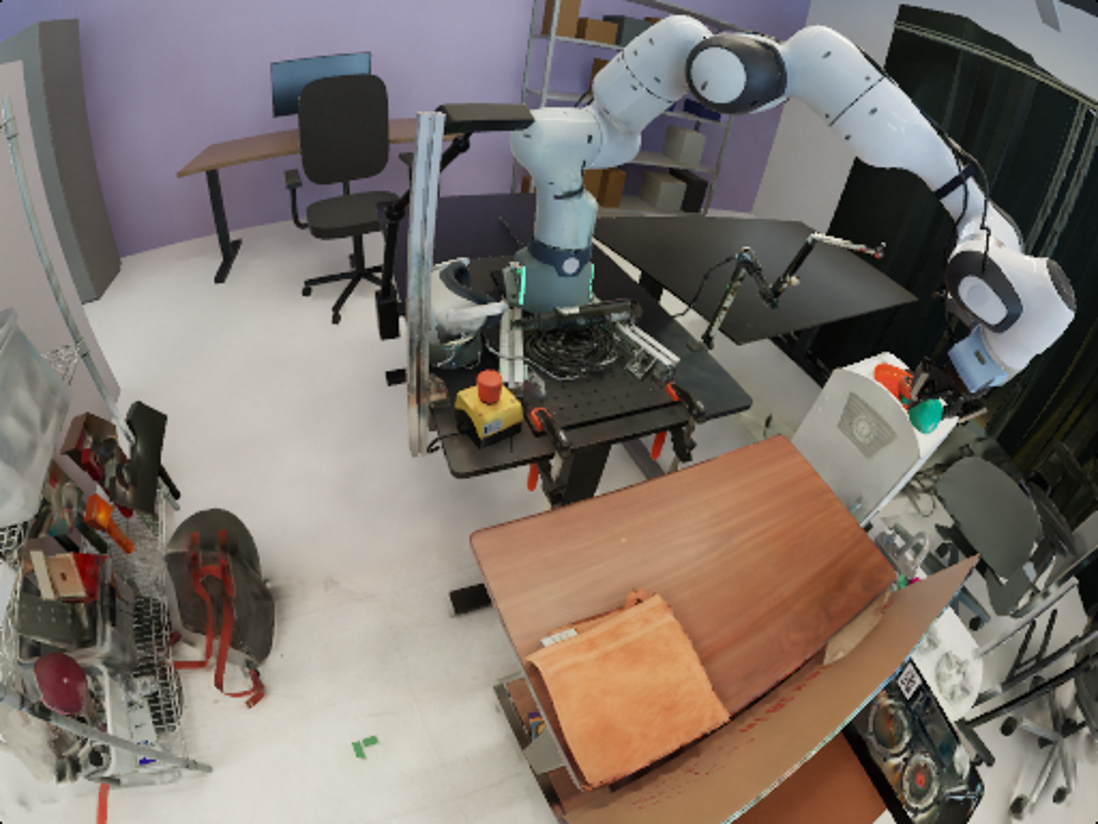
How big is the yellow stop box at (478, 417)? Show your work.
Physical span ≈ 9.6 cm
Edge pixels: (459, 431), (511, 395)
Apparent span = √((511 - 459)² + (431 - 395)²) = 63 px
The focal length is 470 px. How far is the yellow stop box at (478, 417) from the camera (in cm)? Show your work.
Depth = focal length · physical span / apparent span = 470 · 9.6 / 63 = 71.6 cm
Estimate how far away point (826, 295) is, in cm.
141.8
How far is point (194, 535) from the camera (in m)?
1.051
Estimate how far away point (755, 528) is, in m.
0.639
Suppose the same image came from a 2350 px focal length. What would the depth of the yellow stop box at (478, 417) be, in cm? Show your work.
Depth = focal length · physical span / apparent span = 2350 · 9.6 / 63 = 358.1 cm
